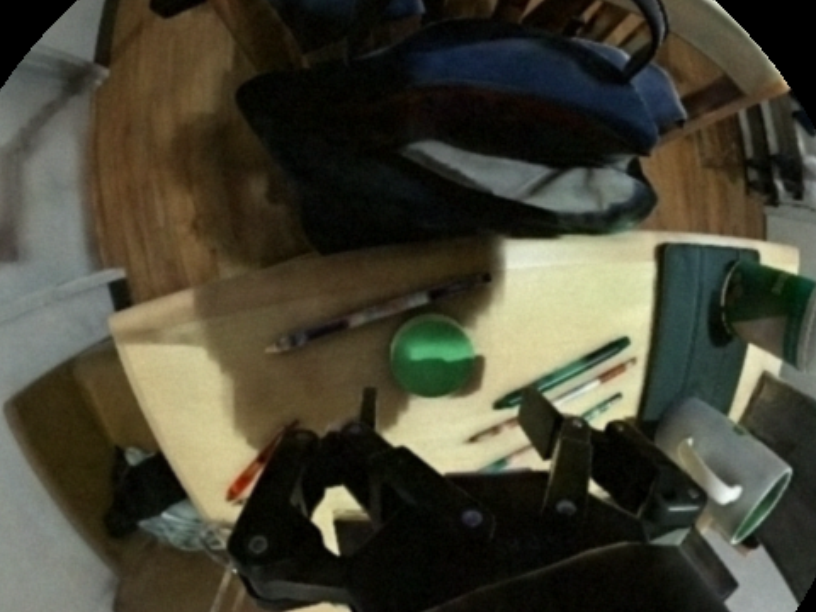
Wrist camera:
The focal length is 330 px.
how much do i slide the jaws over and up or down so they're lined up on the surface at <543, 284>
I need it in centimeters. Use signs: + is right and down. [+8.4, -5.2]
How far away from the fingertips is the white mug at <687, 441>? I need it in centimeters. 23.6
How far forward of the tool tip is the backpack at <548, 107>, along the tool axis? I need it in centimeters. 1.1
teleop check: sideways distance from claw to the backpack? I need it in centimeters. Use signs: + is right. +5.5
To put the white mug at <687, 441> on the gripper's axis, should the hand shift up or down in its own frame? down
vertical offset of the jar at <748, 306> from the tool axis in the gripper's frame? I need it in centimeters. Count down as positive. -6.1
